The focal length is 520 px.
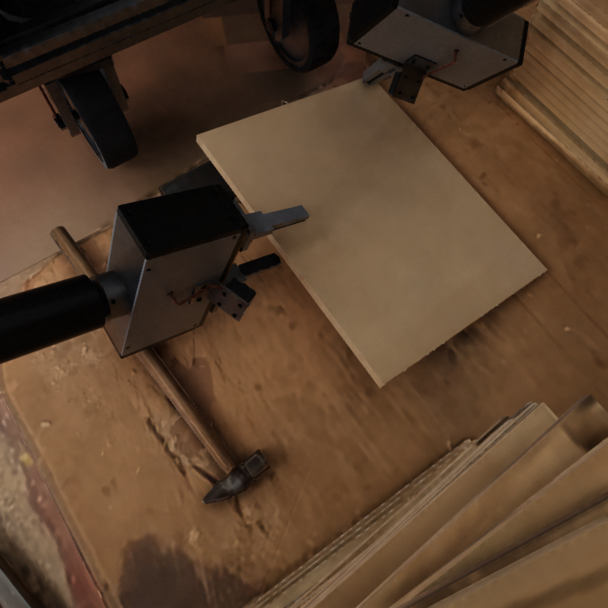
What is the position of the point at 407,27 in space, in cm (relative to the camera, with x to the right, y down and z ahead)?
(9.4, -25.2, 47.2)

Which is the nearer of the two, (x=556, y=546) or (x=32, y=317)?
(x=556, y=546)

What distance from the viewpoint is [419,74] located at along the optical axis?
54.1 cm

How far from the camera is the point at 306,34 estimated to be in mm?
710

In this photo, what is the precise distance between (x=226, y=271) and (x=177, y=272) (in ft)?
0.180

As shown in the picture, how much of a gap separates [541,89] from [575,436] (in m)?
0.471

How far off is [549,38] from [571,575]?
545mm

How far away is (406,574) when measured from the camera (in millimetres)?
264

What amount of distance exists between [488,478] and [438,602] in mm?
127

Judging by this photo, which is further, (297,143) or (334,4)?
(334,4)

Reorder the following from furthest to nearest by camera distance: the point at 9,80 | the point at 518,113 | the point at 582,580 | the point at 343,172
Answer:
1. the point at 518,113
2. the point at 343,172
3. the point at 9,80
4. the point at 582,580

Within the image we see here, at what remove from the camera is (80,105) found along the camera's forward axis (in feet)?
1.923

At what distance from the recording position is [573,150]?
62.1 centimetres

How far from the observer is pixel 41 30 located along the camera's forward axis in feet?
1.518

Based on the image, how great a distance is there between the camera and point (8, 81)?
46.0cm

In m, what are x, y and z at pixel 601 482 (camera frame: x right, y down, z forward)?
(0.146, 0.088, 0.256)

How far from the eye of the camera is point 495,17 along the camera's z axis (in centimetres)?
43.9
